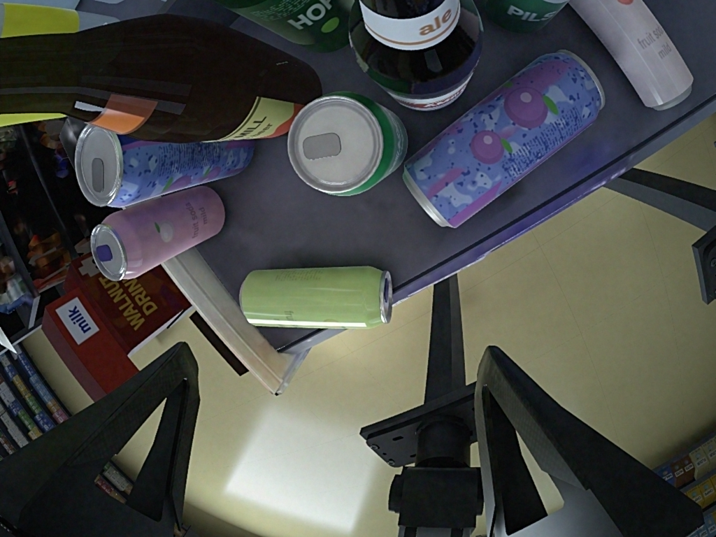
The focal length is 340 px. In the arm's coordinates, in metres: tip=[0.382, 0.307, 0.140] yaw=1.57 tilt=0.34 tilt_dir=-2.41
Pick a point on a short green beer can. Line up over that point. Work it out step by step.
Short green beer can: pixel (354, 142)
Spot straight below the gripper: (404, 211)
Error right in the image ≈ -0.019 m
Error up in the image ≈ 0.064 m
Image right, in the arm's axes = (cos(yaw), sin(yaw)) = (cos(1.57), sin(1.57)) = (0.001, 1.000)
Image up, in the arm's axes = (-sin(yaw), cos(yaw)) = (-1.000, 0.001)
Move = error right · image right + error up · image up = -0.019 · (0.001, 1.000) + 0.064 · (-1.000, 0.001) = (-0.064, -0.019) m
New position = tip + move = (0.382, 0.307) + (-0.064, -0.019) = (0.318, 0.288) m
Length of the move = √((-0.064)² + (-0.019)²) = 0.067 m
Already lined up (within 0.02 m)? 0.067 ≥ 0.02, so no
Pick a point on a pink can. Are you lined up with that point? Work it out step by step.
Pink can: pixel (124, 247)
Spot straight below the gripper: (404, 211)
Error right in the image ≈ -0.192 m
Error up in the image ≈ 0.000 m
Image right, in the arm's axes = (cos(yaw), sin(yaw)) = (cos(1.57), sin(1.57)) = (0.001, 1.000)
Image up, in the arm's axes = (-sin(yaw), cos(yaw)) = (-1.000, 0.001)
Move = error right · image right + error up · image up = -0.192 · (0.001, 1.000) + 0.000 · (-1.000, 0.001) = (0.000, -0.192) m
New position = tip + move = (0.382, 0.307) + (0.000, -0.192) = (0.382, 0.115) m
Length of the move = √(0.000² + (-0.192)²) = 0.192 m
Lined up (within 0.02 m)? 0.192 ≥ 0.02, so no
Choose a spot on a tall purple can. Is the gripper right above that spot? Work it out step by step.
Tall purple can: pixel (513, 147)
Spot straight below the gripper: (404, 211)
Error right in the image ≈ 0.080 m
Error up in the image ≈ 0.067 m
Image right, in the arm's axes = (cos(yaw), sin(yaw)) = (cos(1.57), sin(1.57)) = (0.001, 1.000)
Image up, in the arm's axes = (-sin(yaw), cos(yaw)) = (-1.000, 0.001)
Move = error right · image right + error up · image up = 0.080 · (0.001, 1.000) + 0.067 · (-1.000, 0.001) = (-0.067, 0.080) m
New position = tip + move = (0.382, 0.307) + (-0.067, 0.080) = (0.315, 0.387) m
Length of the move = √((-0.067)² + 0.080²) = 0.104 m
Lined up (within 0.02 m)? 0.104 ≥ 0.02, so no
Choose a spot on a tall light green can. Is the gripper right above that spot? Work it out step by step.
Tall light green can: pixel (329, 303)
Spot straight below the gripper: (404, 211)
Error right in the image ≈ -0.055 m
Error up in the image ≈ -0.071 m
Image right, in the arm's axes = (cos(yaw), sin(yaw)) = (cos(1.57), sin(1.57)) = (0.001, 1.000)
Image up, in the arm's axes = (-sin(yaw), cos(yaw)) = (-1.000, 0.001)
Move = error right · image right + error up · image up = -0.055 · (0.001, 1.000) + (-0.071) · (-1.000, 0.001) = (0.071, -0.055) m
New position = tip + move = (0.382, 0.307) + (0.071, -0.055) = (0.453, 0.252) m
Length of the move = √(0.071² + (-0.055)²) = 0.090 m
Lined up (within 0.02 m)? 0.090 ≥ 0.02, so no
